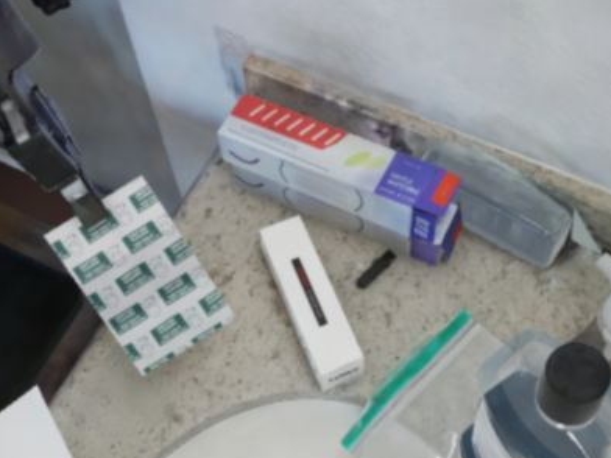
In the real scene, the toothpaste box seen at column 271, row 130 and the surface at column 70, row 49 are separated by 28.6 inches, point to point.
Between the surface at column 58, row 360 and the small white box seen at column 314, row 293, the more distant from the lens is the surface at column 58, row 360.
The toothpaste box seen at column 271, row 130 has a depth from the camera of 38.2 inches.
